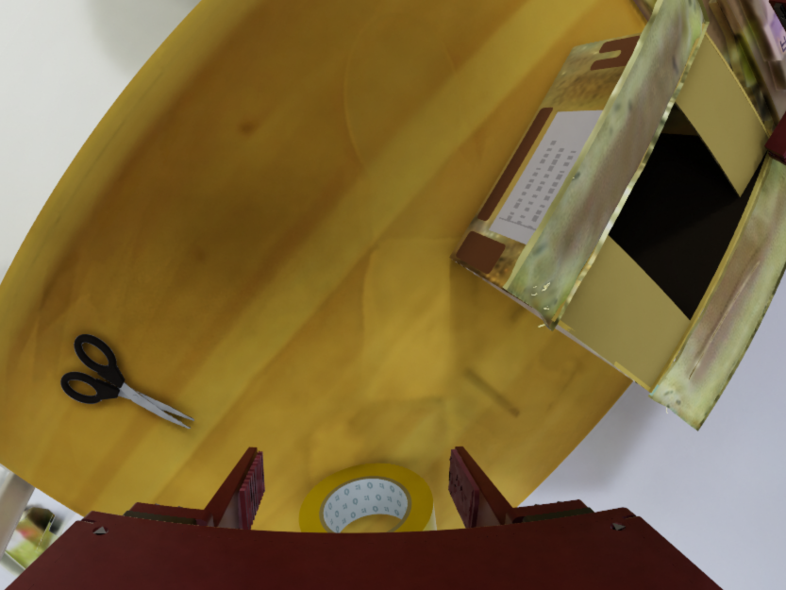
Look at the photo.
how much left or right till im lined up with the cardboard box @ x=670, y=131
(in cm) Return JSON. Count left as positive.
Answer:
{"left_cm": -31.5}
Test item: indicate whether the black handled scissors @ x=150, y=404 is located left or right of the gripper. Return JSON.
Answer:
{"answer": "left"}
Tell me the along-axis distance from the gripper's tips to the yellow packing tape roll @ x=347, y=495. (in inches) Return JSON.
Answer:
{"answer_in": 8.6}
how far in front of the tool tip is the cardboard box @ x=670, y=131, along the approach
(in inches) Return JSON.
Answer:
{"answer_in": 7.1}
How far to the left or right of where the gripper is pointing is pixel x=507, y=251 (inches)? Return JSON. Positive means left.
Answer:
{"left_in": -4.4}
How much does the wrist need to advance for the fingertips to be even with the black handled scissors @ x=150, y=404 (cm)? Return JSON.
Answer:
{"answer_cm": 17.5}
